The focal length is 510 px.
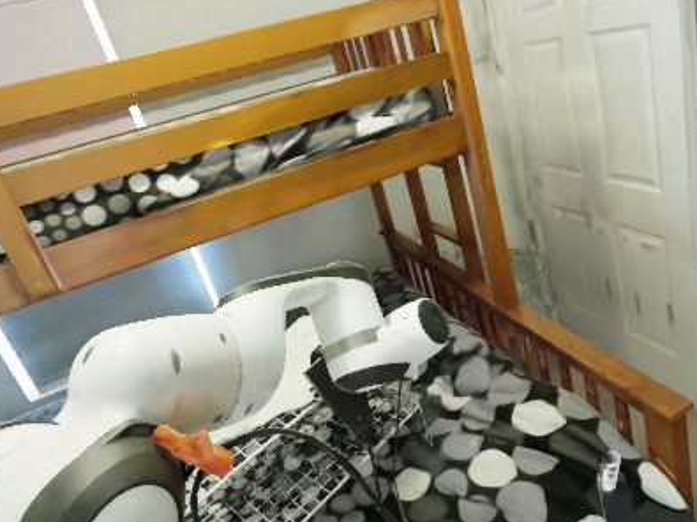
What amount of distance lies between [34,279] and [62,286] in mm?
57

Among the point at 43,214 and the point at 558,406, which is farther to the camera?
the point at 558,406

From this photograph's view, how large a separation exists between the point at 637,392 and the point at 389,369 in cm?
64.8

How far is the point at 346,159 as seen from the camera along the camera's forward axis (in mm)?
1230

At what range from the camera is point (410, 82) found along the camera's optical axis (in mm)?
1222

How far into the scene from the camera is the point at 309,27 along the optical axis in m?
1.125

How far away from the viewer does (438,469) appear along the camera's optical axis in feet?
3.894

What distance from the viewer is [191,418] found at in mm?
459

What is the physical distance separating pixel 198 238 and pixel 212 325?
728mm

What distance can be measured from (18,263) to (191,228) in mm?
314

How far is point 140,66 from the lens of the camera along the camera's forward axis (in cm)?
106.0

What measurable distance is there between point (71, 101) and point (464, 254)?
1220 mm

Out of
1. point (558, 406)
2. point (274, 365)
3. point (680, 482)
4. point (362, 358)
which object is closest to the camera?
point (274, 365)

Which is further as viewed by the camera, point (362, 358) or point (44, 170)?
point (44, 170)

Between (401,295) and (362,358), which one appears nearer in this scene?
(362,358)

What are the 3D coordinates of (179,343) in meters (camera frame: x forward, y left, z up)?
(0.456, 0.139, -0.068)

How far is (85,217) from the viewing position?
3.698 ft

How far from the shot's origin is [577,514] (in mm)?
1033

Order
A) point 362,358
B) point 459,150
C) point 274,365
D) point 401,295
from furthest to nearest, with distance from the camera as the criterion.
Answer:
point 401,295 → point 459,150 → point 362,358 → point 274,365

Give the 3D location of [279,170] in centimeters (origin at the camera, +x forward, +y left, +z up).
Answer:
(121.3, 15.4, 21.4)

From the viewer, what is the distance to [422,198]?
2.058 metres

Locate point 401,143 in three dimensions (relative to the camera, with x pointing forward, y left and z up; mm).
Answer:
(1258, -137, 294)

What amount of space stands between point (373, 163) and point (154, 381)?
0.913 metres
